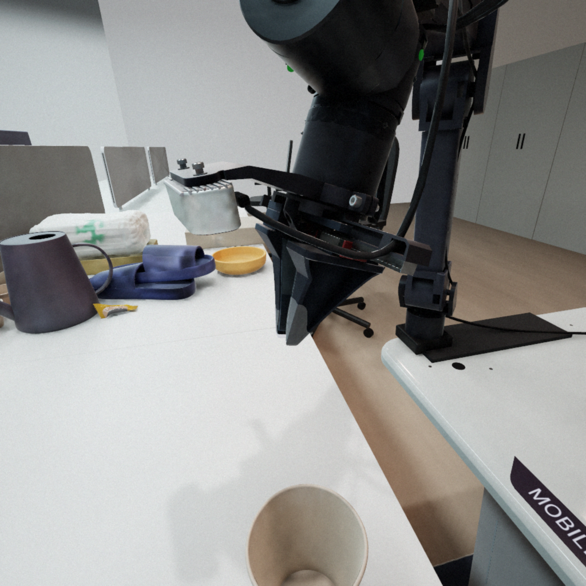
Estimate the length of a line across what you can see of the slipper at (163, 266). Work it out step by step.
Physical span ≈ 9.0 cm
Edge pixels: (162, 244), (165, 281)
Apparent span = √((165 − 162)² + (281 − 244)²) = 37 px
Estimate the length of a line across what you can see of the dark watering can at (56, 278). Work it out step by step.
Physical span ≈ 19.9 cm
Edge pixels: (56, 231), (56, 331)
Apparent span = 331 − 231 = 100 px
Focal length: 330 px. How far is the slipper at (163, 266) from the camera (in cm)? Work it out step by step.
Distance from the camera = focal length × physical span / apparent span = 330 × 9.0 / 37 = 80.3 cm
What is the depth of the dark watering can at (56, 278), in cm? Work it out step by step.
Distance from the camera = focal length × physical span / apparent span = 330 × 19.9 / 100 = 65.7 cm
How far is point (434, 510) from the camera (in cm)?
104.5
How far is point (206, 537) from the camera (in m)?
0.30
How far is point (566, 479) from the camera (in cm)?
33.9
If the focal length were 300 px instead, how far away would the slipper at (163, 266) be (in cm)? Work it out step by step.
Distance from the camera = focal length × physical span / apparent span = 300 × 9.0 / 37 = 73.0 cm
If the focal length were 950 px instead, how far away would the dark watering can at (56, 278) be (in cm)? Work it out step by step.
Distance from the camera = focal length × physical span / apparent span = 950 × 19.9 / 100 = 189.1 cm
